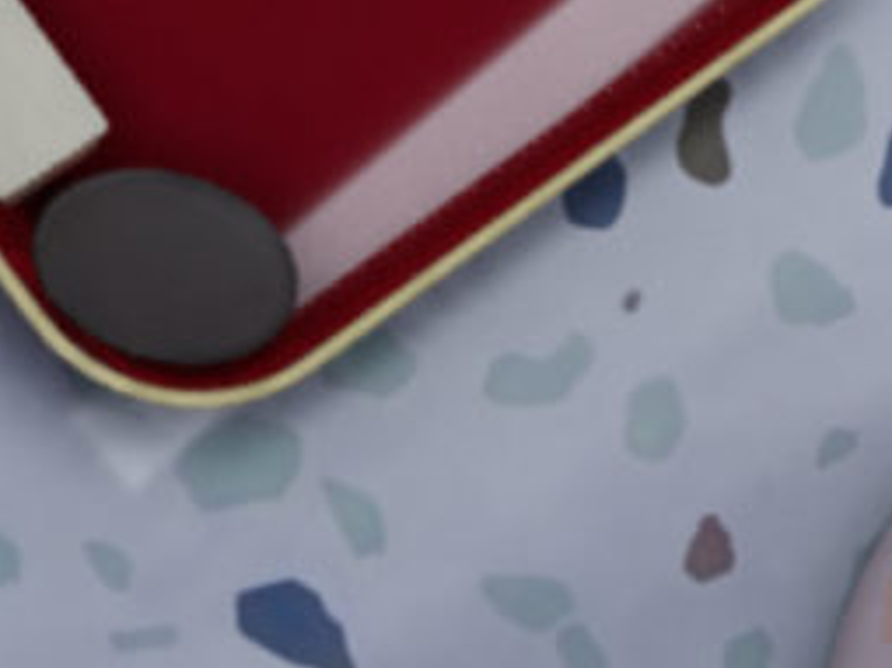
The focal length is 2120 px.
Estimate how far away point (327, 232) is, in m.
0.340
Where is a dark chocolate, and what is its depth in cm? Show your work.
Location: (162, 285)
Edges: (35, 265), (296, 265)
Span in the image = 296 - 35 = 261 px
True span: about 3.9 cm
Depth = focal length * true span / span in the image = 2120 * 3.9 / 261 = 31.7 cm
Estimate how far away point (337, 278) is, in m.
0.340
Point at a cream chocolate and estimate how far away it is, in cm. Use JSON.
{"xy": [1, 138], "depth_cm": 32.1}
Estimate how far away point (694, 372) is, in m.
0.353
